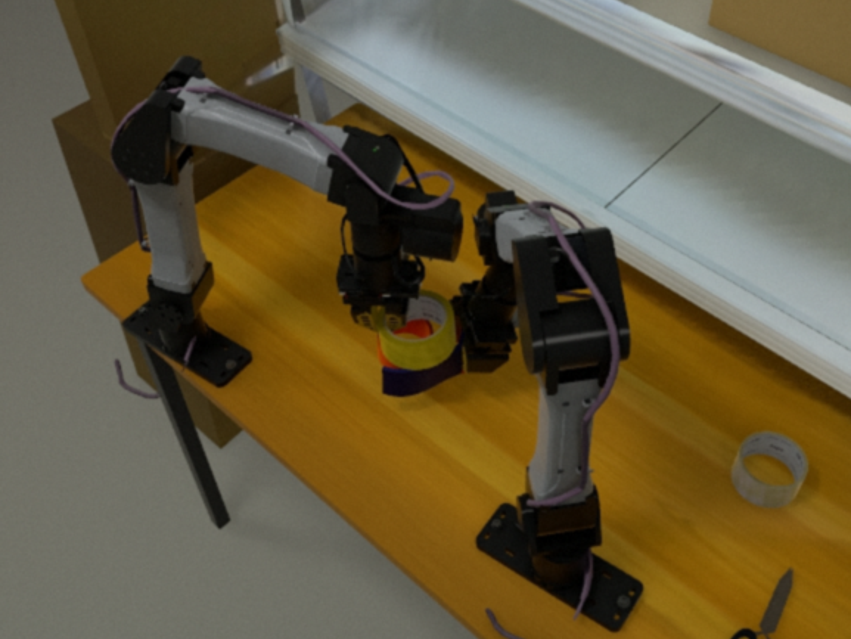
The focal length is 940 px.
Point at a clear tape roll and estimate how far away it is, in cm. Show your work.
Pixel: (783, 495)
Opposite edges: (752, 502), (785, 435)
Size in the image = √((785 - 752)² + (502 - 435)²) = 75 px
Physical size ≈ 9.6 cm
Depth = focal length × physical size / size in the image = 940 × 9.6 / 75 = 120.3 cm
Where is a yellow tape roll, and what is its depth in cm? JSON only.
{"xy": [429, 309], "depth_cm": 123.9}
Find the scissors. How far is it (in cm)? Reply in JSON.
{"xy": [775, 617], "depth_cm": 108.2}
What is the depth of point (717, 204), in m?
1.32
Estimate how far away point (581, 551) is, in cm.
106.6
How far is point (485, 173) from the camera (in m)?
1.43
